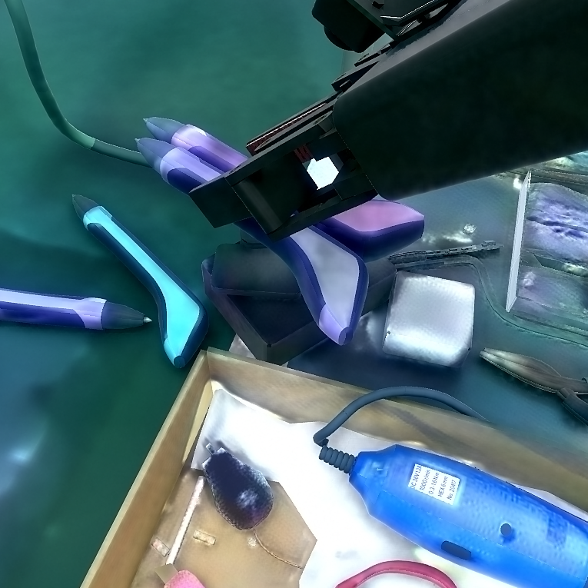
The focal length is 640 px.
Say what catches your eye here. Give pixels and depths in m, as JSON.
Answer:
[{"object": "light blue pen", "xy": [177, 320], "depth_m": 0.418}, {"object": "dark cable", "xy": [456, 403], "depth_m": 0.350}, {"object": "silvery block", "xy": [446, 328], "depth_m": 0.407}, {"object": "clear parts tray", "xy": [539, 313], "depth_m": 0.433}]

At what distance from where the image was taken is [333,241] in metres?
0.313

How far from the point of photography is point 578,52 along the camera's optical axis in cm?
14.5

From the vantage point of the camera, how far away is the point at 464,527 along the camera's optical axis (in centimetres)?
31.2

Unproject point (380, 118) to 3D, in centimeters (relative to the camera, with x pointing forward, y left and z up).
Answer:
(19.4, -2.6, 5.3)

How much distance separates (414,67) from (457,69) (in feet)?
0.049

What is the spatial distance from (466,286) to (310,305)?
0.165m

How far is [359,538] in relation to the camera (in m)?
0.350

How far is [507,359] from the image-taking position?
41.6 cm

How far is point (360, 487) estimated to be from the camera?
13.23 inches

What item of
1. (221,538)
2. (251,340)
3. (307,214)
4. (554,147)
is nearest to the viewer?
(554,147)

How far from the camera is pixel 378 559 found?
0.342m

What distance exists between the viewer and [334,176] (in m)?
0.521

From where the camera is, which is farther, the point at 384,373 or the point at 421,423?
the point at 384,373

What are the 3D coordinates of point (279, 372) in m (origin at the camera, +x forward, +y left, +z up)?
(0.357, 0.008, -0.044)

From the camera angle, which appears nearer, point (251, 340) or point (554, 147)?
point (554, 147)

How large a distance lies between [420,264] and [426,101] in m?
0.292

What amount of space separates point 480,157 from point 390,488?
0.196 metres
